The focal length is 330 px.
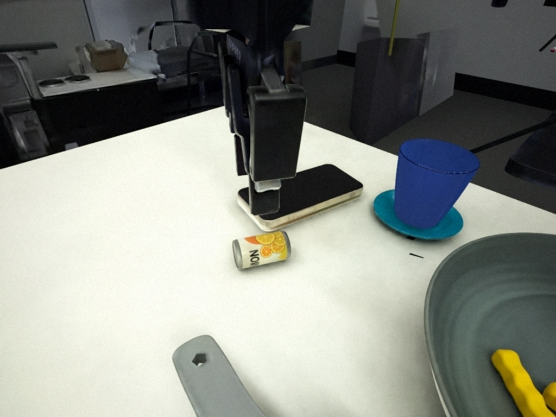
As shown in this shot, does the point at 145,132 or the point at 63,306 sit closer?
the point at 63,306

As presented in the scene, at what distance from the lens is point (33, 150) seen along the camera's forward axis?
1652mm

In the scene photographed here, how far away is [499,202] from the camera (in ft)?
1.37

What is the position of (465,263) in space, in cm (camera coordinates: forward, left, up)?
(24.8, -14.2, -4.1)

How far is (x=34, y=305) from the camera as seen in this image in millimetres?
267

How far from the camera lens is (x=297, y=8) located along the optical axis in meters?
0.17

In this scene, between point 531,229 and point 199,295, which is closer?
point 199,295

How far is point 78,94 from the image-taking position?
1686 mm

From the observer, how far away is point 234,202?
39.5cm

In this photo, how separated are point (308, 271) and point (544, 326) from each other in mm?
178

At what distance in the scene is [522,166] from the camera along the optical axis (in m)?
0.45

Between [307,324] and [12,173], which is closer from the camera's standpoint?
[307,324]

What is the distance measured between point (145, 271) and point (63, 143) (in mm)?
1811

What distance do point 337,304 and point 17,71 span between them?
1.87 meters

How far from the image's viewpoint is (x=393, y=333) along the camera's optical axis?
10.22 inches

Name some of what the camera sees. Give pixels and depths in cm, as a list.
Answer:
- yellow stick (513, 377): 18.5 cm
- pot (222, 387): 15.2 cm
- small toy can (259, 247): 29.7 cm
- blue cup (416, 205): 34.1 cm
- small teal plate (454, 221): 36.6 cm

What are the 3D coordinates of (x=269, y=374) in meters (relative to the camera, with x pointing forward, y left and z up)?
(0.229, 0.006, -0.117)

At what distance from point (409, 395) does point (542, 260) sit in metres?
0.16
